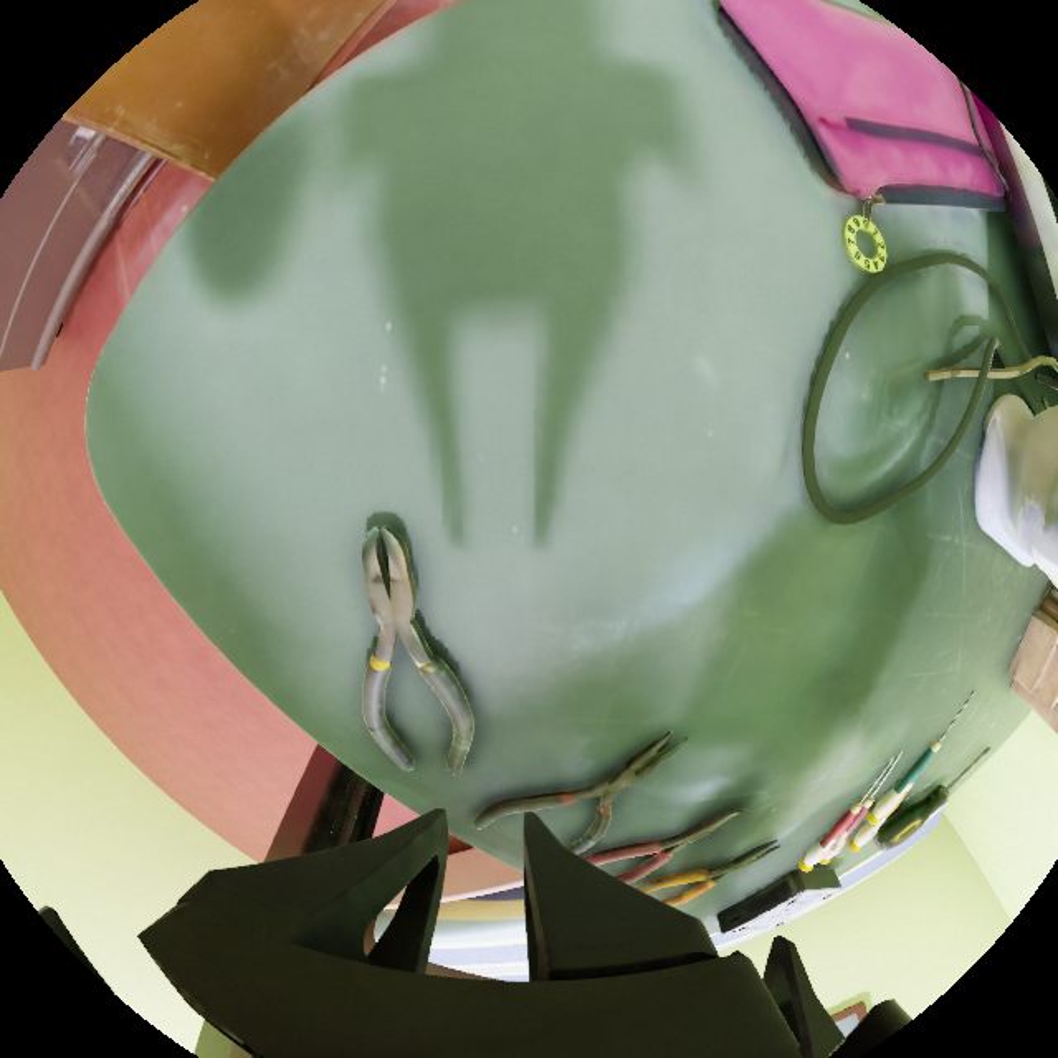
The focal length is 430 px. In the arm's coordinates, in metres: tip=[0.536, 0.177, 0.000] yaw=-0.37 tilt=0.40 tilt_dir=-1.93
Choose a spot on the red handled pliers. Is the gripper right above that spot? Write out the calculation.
Red handled pliers: pixel (648, 847)
Where the gripper would land: (497, 690)
Error right in the image ~ 0.081 m
Error up in the image ~ -0.128 m
Image right, in the arm's axes = (cos(yaw), sin(yaw)) = (cos(-0.37), sin(-0.37)) = (0.932, -0.362)
Image up, in the arm's axes = (-sin(yaw), cos(yaw)) = (0.362, 0.932)
Move = error right * image right + error up * image up = 0.081 * (0.932, -0.362) + (-0.128) * (0.362, 0.932) = (0.029, -0.149) m
Target = tip + move = (0.536, 0.177) + (0.029, -0.149) = (0.565, 0.028) m
Distance to move = sqrt(0.029**2 + (-0.149)**2) = 0.152 m
Lined up (within 0.02 m)? 0.152 >= 0.02, so no
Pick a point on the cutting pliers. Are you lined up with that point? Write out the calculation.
Cutting pliers: pixel (389, 600)
Where the gripper would land: (497, 690)
Error right in the image ~ -0.035 m
Error up in the image ~ 0.043 m
Image right, in the arm's axes = (cos(yaw), sin(yaw)) = (cos(-0.37), sin(-0.37)) = (0.932, -0.362)
Image up, in the arm's axes = (-sin(yaw), cos(yaw)) = (0.362, 0.932)
Move = error right * image right + error up * image up = -0.035 * (0.932, -0.362) + 0.043 * (0.362, 0.932) = (-0.017, 0.053) m
Target = tip + move = (0.536, 0.177) + (-0.017, 0.053) = (0.519, 0.230) m
Distance to move = sqrt((-0.017)**2 + 0.053**2) = 0.056 m
Lined up (within 0.02 m)? 0.056 >= 0.02, so no
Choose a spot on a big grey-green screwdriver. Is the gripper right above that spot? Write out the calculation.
Big grey-green screwdriver: pixel (895, 830)
Where the gripper would land: (497, 690)
Error right in the image ~ 0.339 m
Error up in the image ~ -0.216 m
Image right, in the arm's axes = (cos(yaw), sin(yaw)) = (cos(-0.37), sin(-0.37)) = (0.932, -0.362)
Image up, in the arm's axes = (-sin(yaw), cos(yaw)) = (0.362, 0.932)
Move = error right * image right + error up * image up = 0.339 * (0.932, -0.362) + (-0.216) * (0.362, 0.932) = (0.238, -0.324) m
Target = tip + move = (0.536, 0.177) + (0.238, -0.324) = (0.774, -0.147) m
Distance to move = sqrt(0.238**2 + (-0.324)**2) = 0.402 m
Lined up (within 0.02 m)? 0.402 >= 0.02, so no
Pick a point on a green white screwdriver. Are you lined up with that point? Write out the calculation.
Green white screwdriver: pixel (918, 769)
Where the gripper would land: (497, 690)
Error right in the image ~ 0.308 m
Error up in the image ~ -0.126 m
Image right, in the arm's axes = (cos(yaw), sin(yaw)) = (cos(-0.37), sin(-0.37)) = (0.932, -0.362)
Image up, in the arm's axes = (-sin(yaw), cos(yaw)) = (0.362, 0.932)
Move = error right * image right + error up * image up = 0.308 * (0.932, -0.362) + (-0.126) * (0.362, 0.932) = (0.241, -0.229) m
Target = tip + move = (0.536, 0.177) + (0.241, -0.229) = (0.777, -0.052) m
Distance to move = sqrt(0.241**2 + (-0.229)**2) = 0.332 m
Lined up (within 0.02 m)? 0.332 >= 0.02, so no
